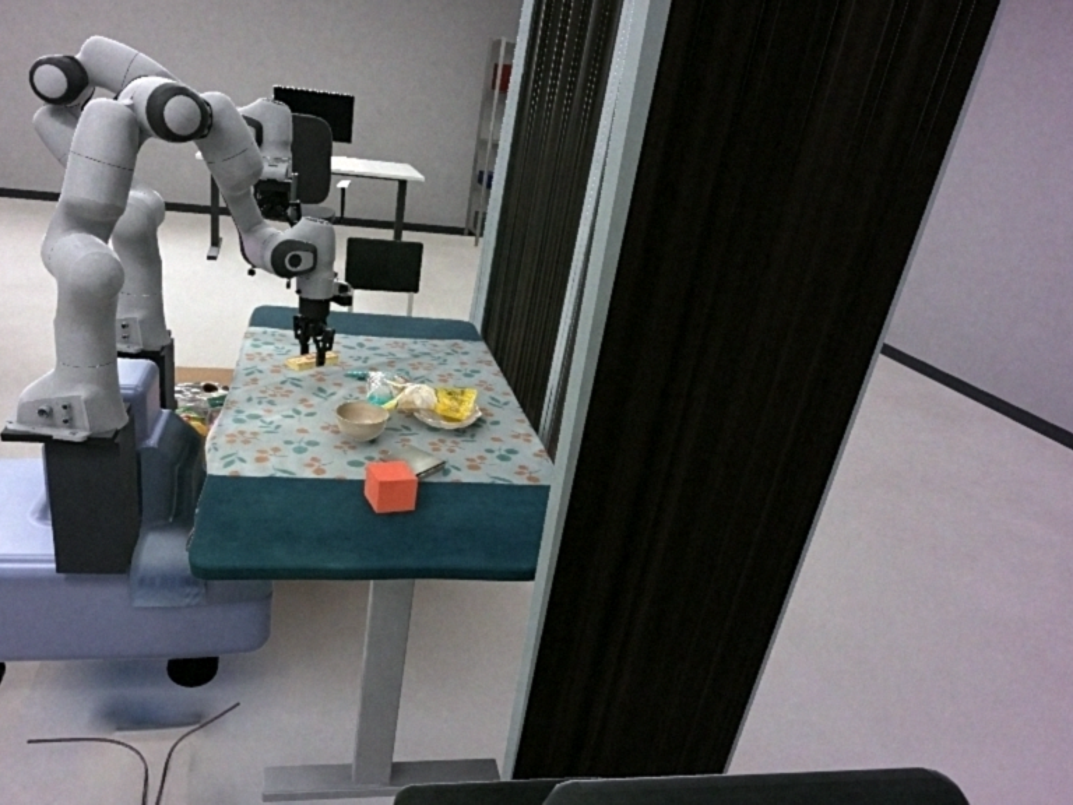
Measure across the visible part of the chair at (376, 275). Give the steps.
Actual size ≈ 30.5 cm
Edges: (345, 273), (420, 278)
Size in the image = √((420 − 345)² + (278 − 273)²) = 75 px
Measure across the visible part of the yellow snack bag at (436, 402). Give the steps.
Actual size ≈ 18.7 cm
Edges: (394, 398), (473, 407)
Size in the image = √((473 − 394)² + (407 − 398)²) = 80 px
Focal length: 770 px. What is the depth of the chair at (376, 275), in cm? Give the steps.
Depth = focal length × actual size / size in the image = 770 × 30.5 / 75 = 313.1 cm
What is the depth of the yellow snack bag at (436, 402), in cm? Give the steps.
Depth = focal length × actual size / size in the image = 770 × 18.7 / 80 = 180.0 cm
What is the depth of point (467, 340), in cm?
241.2
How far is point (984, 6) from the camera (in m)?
1.06
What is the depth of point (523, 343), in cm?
248.2
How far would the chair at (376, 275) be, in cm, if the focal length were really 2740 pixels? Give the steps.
Depth = focal length × actual size / size in the image = 2740 × 30.5 / 75 = 1114.3 cm
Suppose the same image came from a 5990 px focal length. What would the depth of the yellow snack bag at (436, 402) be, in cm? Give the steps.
Depth = focal length × actual size / size in the image = 5990 × 18.7 / 80 = 1400.2 cm
